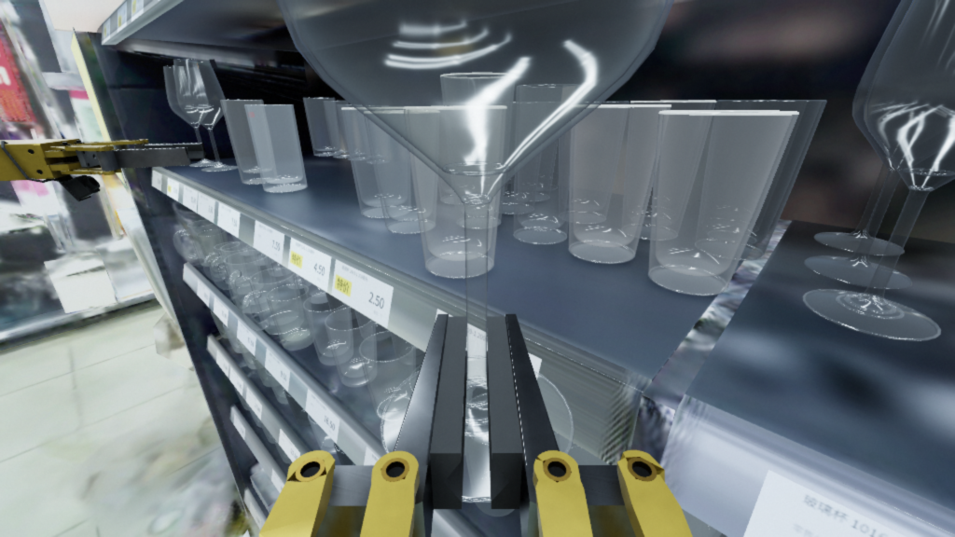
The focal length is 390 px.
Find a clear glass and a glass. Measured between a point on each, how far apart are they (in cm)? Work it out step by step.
Clear glass: pixel (690, 197), depth ≈ 26.2 cm
Glass: pixel (277, 158), depth ≈ 61.8 cm
Offset across the image ≈ 47.9 cm
Depth offset = 61.8 - 26.2 = 35.6 cm
Total distance = √(offset across the image² + depth offset²) = √(47.9² + 35.6²) = 59.7 cm
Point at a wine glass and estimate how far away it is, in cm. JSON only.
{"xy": [902, 107], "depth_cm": 20.7}
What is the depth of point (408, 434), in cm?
9.9
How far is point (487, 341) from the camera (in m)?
0.143
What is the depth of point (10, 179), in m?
0.447
